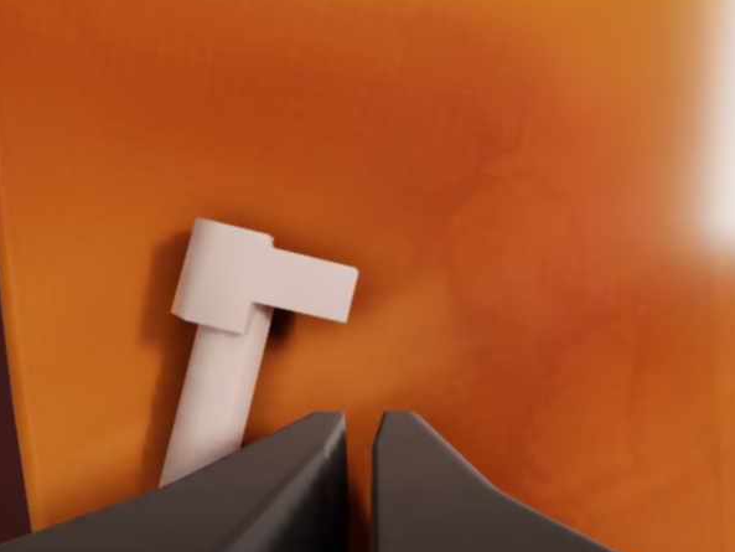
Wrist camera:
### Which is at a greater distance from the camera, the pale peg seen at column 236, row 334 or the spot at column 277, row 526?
the pale peg seen at column 236, row 334

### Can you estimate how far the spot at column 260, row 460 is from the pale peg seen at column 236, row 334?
2.7 cm

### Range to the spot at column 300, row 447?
7.1 cm

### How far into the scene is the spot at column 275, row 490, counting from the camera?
5.8 cm

